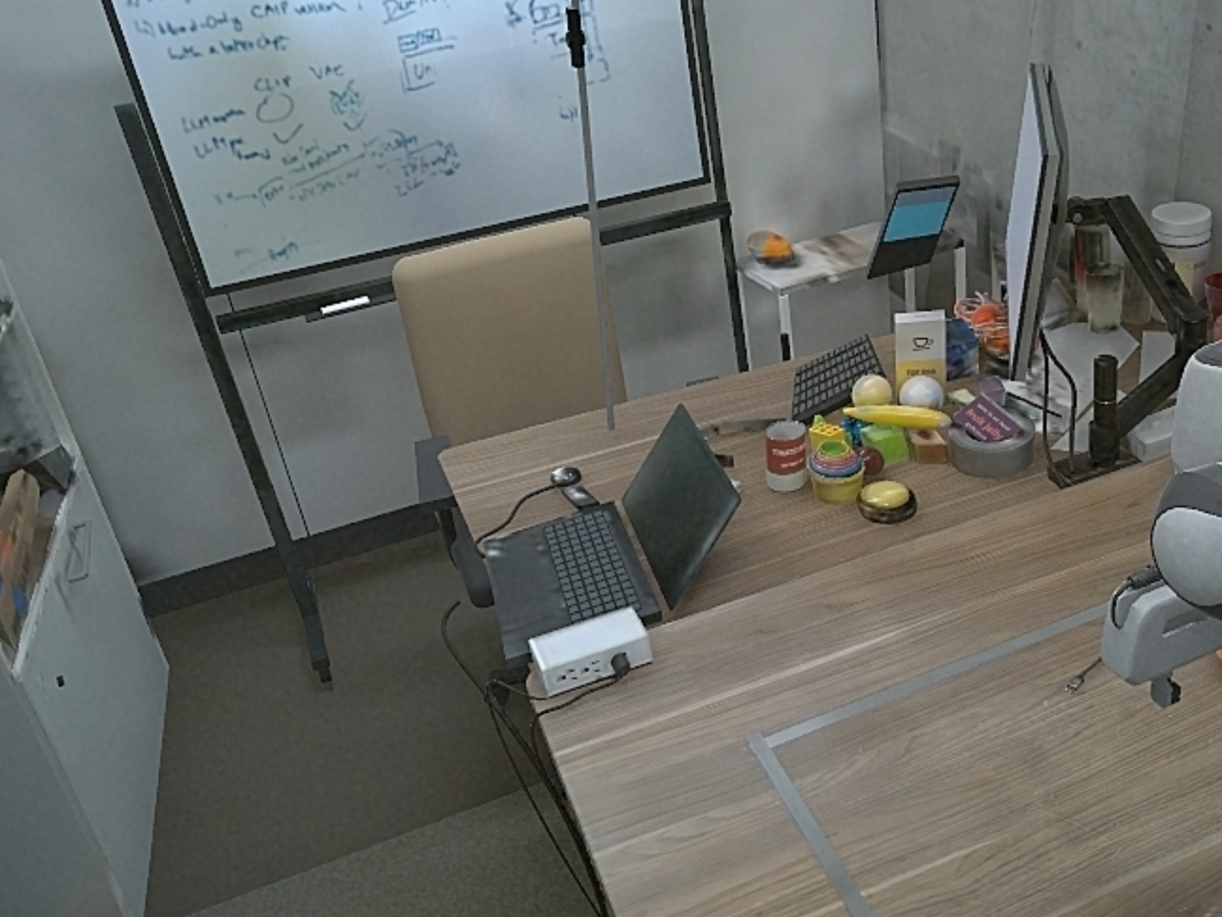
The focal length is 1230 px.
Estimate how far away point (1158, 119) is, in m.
2.412
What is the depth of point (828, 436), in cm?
199.6
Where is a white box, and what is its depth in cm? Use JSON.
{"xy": [589, 665], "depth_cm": 152.9}
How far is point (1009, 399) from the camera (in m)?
2.191
